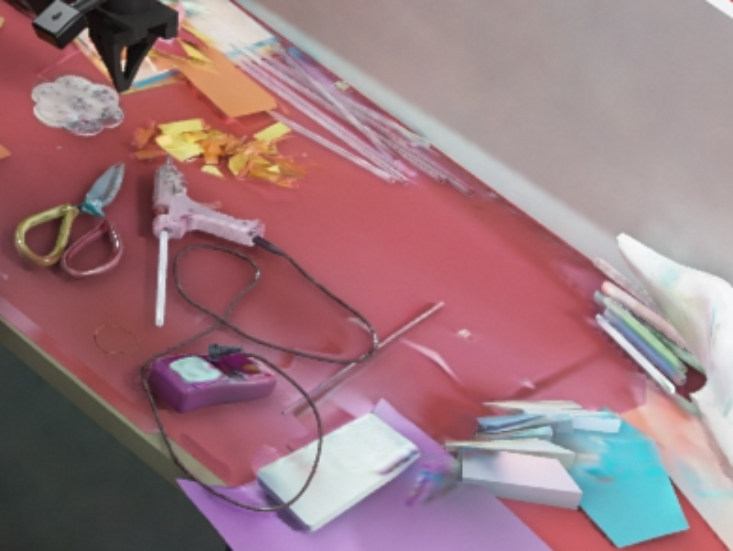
Q1. Depth estimate for the teal sheet seen at column 621, row 476, please. (Unit: meters)
A1. 3.40

Q2. Measure the spot at column 662, row 527 to the pale sheet seen at column 726, row 510, straight line. (Unit: meters)
A2. 0.09

Q3. the pale sheet seen at column 726, row 510 further than 5 m from cam
(Y/N)
A3. N.

Q4. depth of the purple block seen at column 239, row 373
(Unit: meters)
A4. 3.38

Q5. distance camera the spot at column 420, row 525
(Unit: meters)
A5. 3.30

